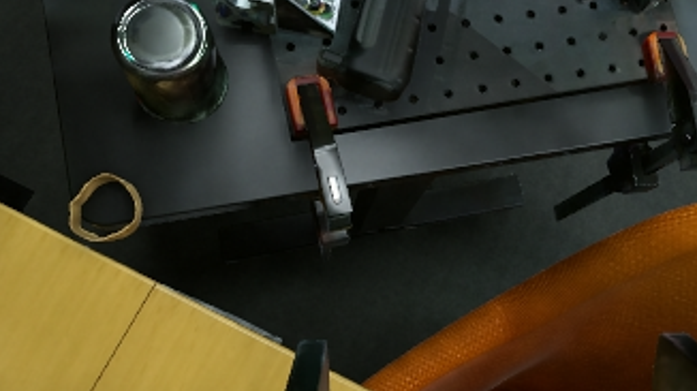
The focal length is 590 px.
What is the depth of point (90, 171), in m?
0.386
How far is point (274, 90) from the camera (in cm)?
41.2
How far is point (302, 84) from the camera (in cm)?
39.0
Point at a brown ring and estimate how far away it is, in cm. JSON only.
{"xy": [93, 182], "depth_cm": 37.6}
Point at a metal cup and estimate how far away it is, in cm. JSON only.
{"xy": [180, 84], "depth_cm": 35.0}
